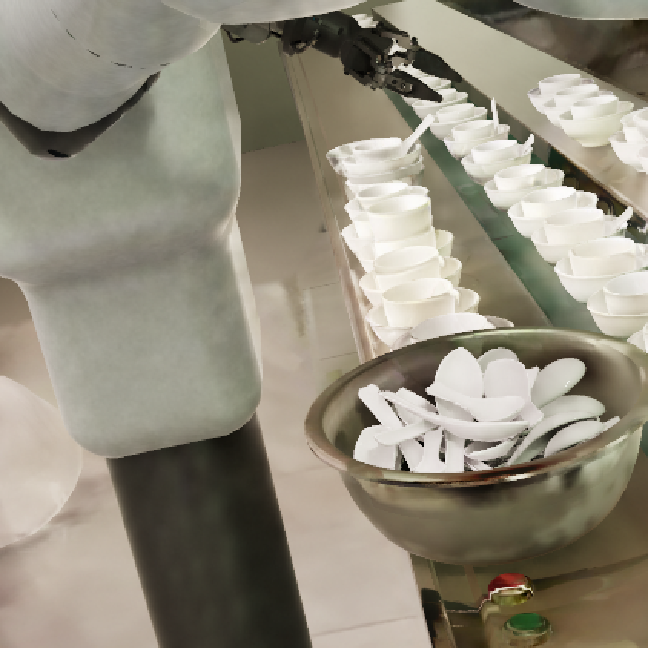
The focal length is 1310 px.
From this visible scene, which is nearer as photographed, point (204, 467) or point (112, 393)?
point (112, 393)

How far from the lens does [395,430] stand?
91.7 centimetres

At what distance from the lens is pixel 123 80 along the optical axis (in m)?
0.631

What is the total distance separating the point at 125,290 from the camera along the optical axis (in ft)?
3.024

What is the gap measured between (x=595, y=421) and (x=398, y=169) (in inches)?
41.23

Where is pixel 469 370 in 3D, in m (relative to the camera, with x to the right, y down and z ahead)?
(0.108, 0.035, 0.980)

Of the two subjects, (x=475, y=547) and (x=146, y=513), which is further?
(x=146, y=513)

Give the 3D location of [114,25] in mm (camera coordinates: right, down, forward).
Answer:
(-86, -122, 539)

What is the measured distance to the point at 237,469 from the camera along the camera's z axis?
1032 mm

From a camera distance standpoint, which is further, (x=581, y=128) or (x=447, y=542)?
(x=581, y=128)

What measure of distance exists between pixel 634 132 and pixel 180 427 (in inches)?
40.64

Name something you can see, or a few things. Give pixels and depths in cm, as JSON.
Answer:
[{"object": "red button", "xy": [519, 593], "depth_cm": 84.1}]

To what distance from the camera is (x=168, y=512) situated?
3.361 ft

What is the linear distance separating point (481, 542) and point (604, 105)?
1264 millimetres

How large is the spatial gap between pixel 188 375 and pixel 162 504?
13.4cm

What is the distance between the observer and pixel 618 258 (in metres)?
1.404

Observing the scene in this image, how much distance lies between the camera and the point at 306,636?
1119mm

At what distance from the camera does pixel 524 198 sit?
67.62 inches
